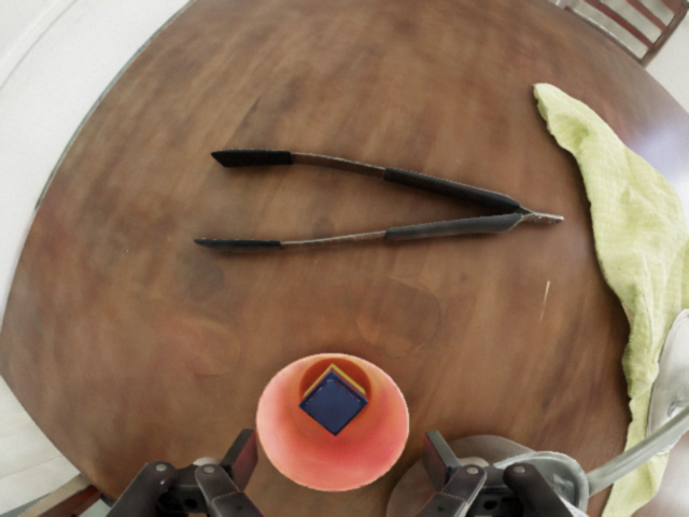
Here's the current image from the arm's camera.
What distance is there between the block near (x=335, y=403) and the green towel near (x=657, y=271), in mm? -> around 361 millimeters
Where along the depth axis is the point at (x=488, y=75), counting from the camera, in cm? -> around 28 centimeters
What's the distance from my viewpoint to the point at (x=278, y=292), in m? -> around 0.23 meters
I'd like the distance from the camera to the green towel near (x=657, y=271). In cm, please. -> around 21 centimeters
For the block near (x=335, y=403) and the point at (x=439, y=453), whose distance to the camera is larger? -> the block near (x=335, y=403)
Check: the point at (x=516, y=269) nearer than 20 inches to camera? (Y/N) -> Y
